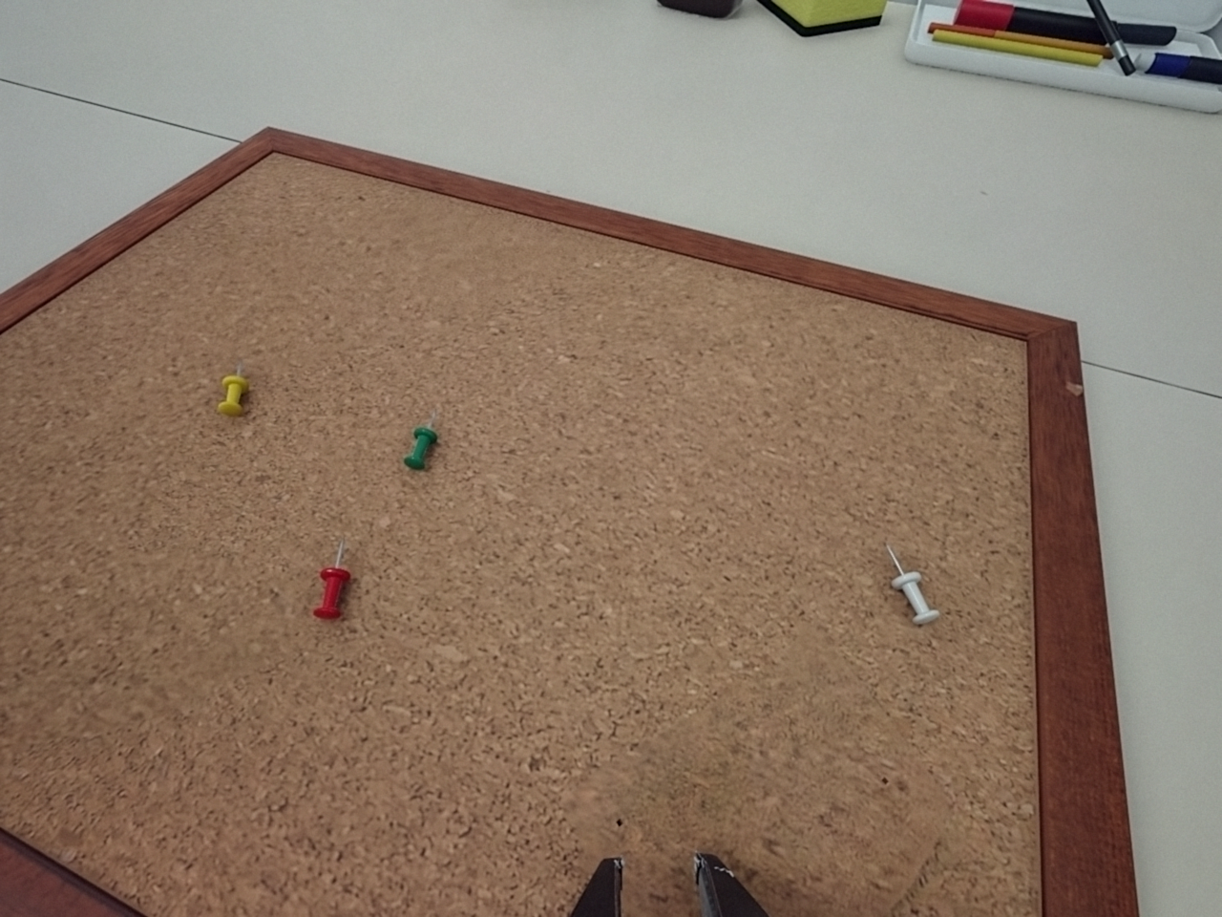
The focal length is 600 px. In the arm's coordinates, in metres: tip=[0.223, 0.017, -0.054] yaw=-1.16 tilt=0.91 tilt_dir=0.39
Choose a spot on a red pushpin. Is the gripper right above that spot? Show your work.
Red pushpin: at (334, 575)
Where the gripper would land: (649, 872)
Error right in the image ≈ -0.083 m
Error up in the image ≈ 0.067 m
Image right, in the arm's axes = (cos(yaw), sin(yaw)) = (cos(-1.16), sin(-1.16)) = (0.399, -0.917)
Image up, in the arm's axes = (-sin(yaw), cos(yaw)) = (0.917, 0.399)
Move = error right × image right + error up × image up = -0.083 × (0.399, -0.917) + 0.067 × (0.917, 0.399) = (0.028, 0.103) m
New position = tip + move = (0.223, 0.017) + (0.028, 0.103) = (0.251, 0.120) m
Length of the move = √(0.028² + 0.103²) = 0.107 m
Lined up (within 0.02 m)? 0.107 ≥ 0.02, so no
